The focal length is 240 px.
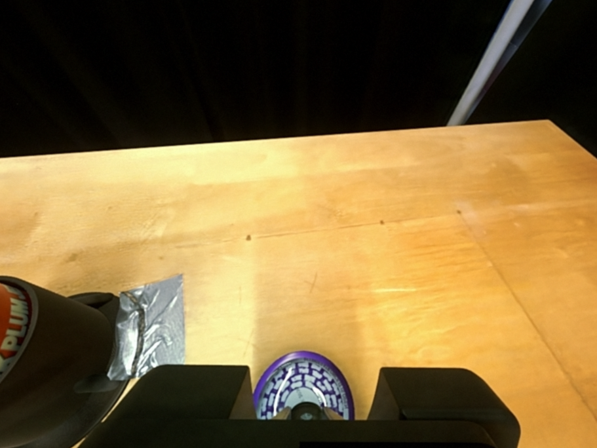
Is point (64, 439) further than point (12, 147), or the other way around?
point (12, 147)

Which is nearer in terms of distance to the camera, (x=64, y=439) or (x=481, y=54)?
(x=64, y=439)

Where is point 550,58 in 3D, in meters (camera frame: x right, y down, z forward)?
(0.419, -0.275, 0.362)

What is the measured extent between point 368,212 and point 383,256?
0.05 m

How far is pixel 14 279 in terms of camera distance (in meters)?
0.14

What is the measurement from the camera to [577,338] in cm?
17.0

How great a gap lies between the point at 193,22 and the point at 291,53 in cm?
18.5

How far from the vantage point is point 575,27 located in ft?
1.09

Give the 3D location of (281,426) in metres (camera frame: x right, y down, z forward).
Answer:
(-0.002, 0.029, 0.034)

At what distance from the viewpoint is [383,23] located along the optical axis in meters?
0.45

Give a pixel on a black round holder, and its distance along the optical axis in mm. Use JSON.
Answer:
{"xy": [52, 407], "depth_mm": 138}

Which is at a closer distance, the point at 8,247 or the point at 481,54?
the point at 8,247

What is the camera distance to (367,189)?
262mm

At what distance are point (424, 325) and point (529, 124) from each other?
1.197 feet

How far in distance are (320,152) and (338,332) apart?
21.1 cm

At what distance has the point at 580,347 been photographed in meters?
0.17

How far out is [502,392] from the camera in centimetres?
15.4

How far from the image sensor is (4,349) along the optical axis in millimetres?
115
